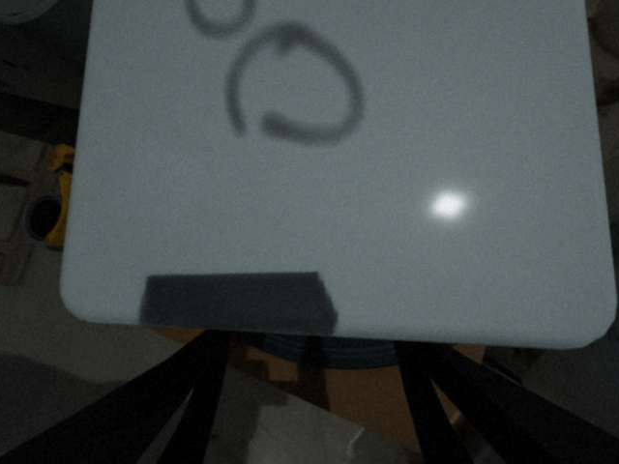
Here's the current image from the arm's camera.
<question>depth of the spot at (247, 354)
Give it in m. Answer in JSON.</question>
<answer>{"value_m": 0.257}</answer>
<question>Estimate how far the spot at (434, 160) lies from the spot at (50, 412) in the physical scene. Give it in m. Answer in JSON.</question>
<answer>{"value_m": 0.690}</answer>
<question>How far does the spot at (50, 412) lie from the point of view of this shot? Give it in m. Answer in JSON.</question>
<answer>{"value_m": 0.454}</answer>
